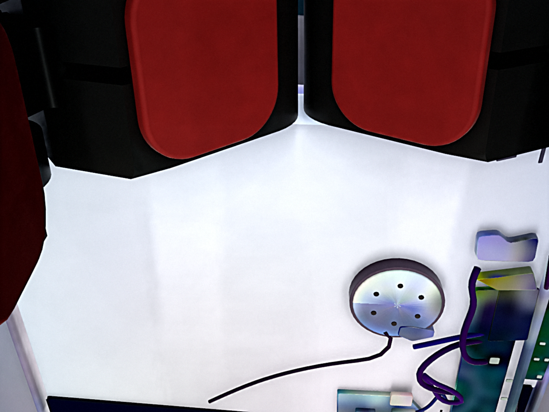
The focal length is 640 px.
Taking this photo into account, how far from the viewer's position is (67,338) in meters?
0.202

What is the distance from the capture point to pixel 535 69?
0.365 feet

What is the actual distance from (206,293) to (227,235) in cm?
2.3

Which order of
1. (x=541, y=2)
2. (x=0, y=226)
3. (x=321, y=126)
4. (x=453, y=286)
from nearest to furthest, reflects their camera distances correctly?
(x=0, y=226)
(x=541, y=2)
(x=321, y=126)
(x=453, y=286)

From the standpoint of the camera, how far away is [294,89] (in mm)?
132

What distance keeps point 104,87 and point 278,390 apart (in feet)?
0.430

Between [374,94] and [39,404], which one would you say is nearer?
[374,94]

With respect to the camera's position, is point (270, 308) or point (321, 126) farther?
point (270, 308)

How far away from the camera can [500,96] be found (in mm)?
111

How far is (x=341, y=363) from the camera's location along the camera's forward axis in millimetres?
191

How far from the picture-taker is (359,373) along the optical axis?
0.651ft

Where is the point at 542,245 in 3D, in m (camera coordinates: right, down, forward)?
(0.070, 0.010, 0.165)

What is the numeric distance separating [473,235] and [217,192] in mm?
68

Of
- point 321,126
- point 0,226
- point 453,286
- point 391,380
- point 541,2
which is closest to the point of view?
point 0,226

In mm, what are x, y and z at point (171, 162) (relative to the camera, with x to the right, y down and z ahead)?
(-19, -8, 117)

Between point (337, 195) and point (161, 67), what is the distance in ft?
0.230

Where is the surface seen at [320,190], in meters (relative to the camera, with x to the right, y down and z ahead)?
(0.012, -0.004, 0.162)

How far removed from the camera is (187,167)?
0.162 m

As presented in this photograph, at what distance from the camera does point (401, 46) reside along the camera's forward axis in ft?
0.373

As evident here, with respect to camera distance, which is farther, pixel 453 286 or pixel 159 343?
pixel 159 343

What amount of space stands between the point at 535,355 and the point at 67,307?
0.166 metres

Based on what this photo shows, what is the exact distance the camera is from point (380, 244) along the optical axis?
0.558 ft

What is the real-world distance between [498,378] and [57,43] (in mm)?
155
